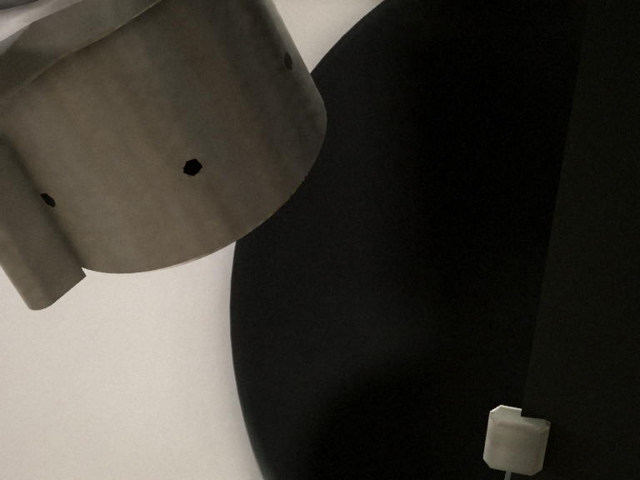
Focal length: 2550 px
shallower of the point at <502, 463> and the point at <552, 145>	point at <502, 463>
shallower of the point at <636, 315> and the point at <463, 222>	point at <636, 315>
range the point at <317, 329> to the point at <485, 187> (millimeters)	52
true distance the point at <463, 222> to the point at <552, 145> (millimeters)	30
viewer distance to the point at <485, 187> (millimeters)	582
sensor-to-point at <349, 152> distance (millimeters)	592
viewer distance to the point at <317, 329> (millimeters)	567
